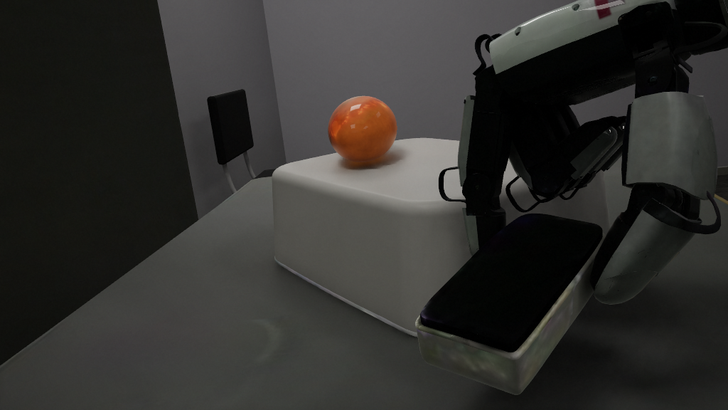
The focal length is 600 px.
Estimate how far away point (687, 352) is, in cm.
34.2
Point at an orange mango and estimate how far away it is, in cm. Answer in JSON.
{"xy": [367, 134], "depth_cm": 49.5}
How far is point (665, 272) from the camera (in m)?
0.454
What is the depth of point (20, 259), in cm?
66.3
